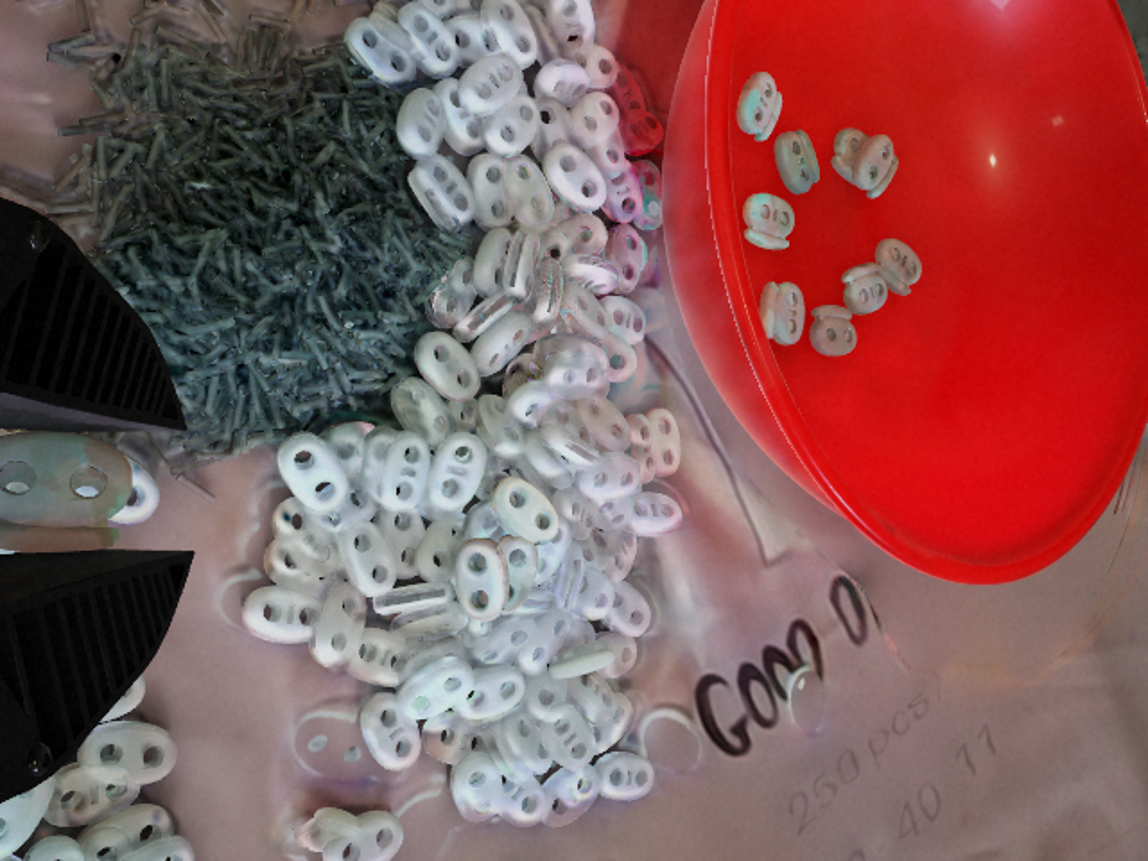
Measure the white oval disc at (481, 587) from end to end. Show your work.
True span ≈ 2.3 cm
Opposite edges: (481, 538), (481, 622)
Span in the image = 622 − 538 = 84 px
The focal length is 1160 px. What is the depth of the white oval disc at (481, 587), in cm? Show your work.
Depth = focal length × true span / span in the image = 1160 × 2.3 / 84 = 31.8 cm
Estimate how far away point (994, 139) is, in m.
0.479
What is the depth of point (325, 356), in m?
0.306
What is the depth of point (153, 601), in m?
0.168
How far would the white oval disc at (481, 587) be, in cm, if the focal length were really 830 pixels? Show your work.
Depth = focal length × true span / span in the image = 830 × 2.3 / 84 = 22.7 cm
